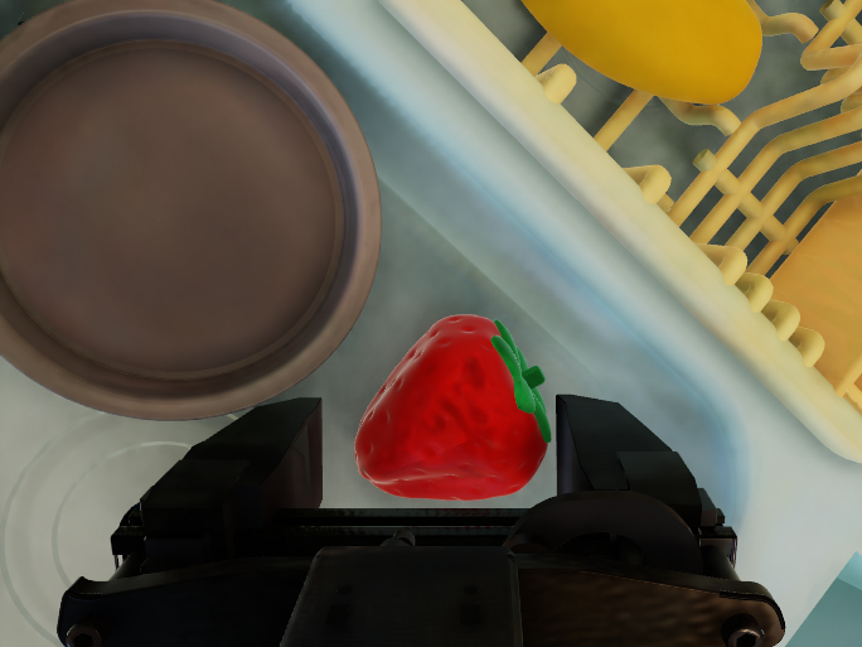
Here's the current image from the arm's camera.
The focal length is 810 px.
Measured at the fingertips, my distance to pixel (684, 158) is 97mm.
Measured against the claw, pixel (650, 91) lies right.
Moving straight along its axis, the tool tip reaches the level of pixel (650, 91) after 23mm.
From the wrist cam's viewpoint, getting the tool on pixel (650, 91) means going up.
